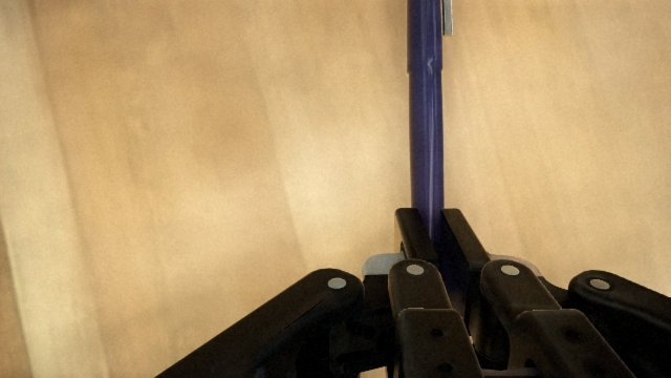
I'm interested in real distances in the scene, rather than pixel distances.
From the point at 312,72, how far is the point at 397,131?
0.04 m

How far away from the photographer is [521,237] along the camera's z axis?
8.08 inches

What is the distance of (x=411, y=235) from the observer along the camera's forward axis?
144mm

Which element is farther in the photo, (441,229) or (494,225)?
(494,225)

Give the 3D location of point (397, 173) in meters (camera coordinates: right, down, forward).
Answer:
(0.024, -0.006, 0.206)

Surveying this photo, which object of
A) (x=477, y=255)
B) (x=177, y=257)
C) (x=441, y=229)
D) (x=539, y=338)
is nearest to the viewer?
(x=539, y=338)

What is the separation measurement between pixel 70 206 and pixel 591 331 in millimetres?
180

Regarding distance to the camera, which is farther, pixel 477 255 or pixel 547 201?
pixel 547 201

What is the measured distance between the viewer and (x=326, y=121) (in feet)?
0.68

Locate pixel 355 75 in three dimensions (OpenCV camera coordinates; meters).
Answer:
(0.008, -0.044, 0.209)

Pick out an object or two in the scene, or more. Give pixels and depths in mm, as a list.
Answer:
- purple-blue pen (425, 66): 169 mm

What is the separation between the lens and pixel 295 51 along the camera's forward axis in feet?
0.69

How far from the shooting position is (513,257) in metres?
0.14

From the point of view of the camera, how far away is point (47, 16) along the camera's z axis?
20.7 cm

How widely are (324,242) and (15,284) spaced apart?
0.377 ft

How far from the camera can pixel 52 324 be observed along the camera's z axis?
196 millimetres

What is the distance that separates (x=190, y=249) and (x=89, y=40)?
0.09 metres

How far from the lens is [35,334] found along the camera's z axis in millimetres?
196
